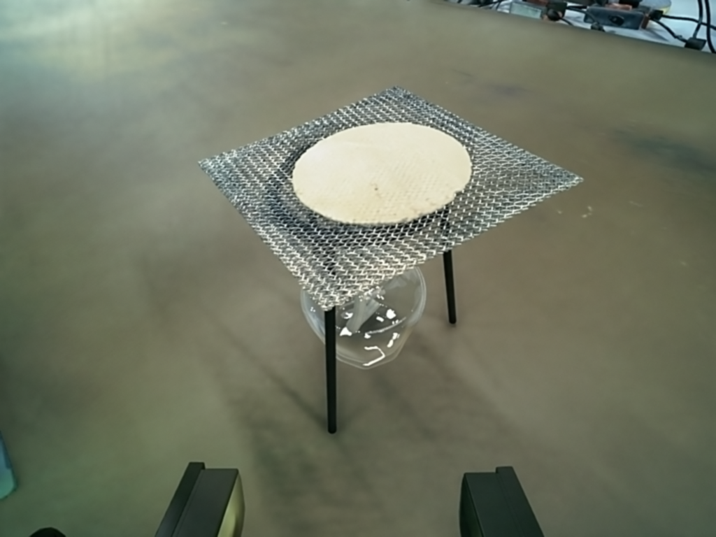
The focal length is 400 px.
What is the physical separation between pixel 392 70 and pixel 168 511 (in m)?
0.64

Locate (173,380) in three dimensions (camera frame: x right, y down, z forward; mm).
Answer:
(-122, 74, 264)

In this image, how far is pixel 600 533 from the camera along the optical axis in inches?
7.57

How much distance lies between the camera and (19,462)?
0.23 meters

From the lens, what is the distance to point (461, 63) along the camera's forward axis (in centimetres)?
62.2

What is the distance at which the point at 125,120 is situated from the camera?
0.55 meters

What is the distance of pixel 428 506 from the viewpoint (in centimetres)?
20.4

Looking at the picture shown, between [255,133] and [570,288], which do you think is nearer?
[570,288]

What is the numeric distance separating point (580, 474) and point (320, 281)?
18.4 cm

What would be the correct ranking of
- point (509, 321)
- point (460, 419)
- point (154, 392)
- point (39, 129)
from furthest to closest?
point (39, 129)
point (509, 321)
point (154, 392)
point (460, 419)

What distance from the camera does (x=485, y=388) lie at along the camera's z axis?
24.7cm

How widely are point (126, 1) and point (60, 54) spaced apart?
430mm

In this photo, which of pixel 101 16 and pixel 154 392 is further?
pixel 101 16

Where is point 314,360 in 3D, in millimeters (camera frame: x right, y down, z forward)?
(-29, 61, 268)

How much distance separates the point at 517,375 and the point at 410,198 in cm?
15.2

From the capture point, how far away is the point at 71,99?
613 mm

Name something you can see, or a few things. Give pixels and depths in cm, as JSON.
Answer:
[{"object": "wire gauze", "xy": [370, 182], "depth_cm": 17.5}, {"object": "black tripod", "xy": [332, 412], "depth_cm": 22.0}]

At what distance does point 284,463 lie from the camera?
223mm
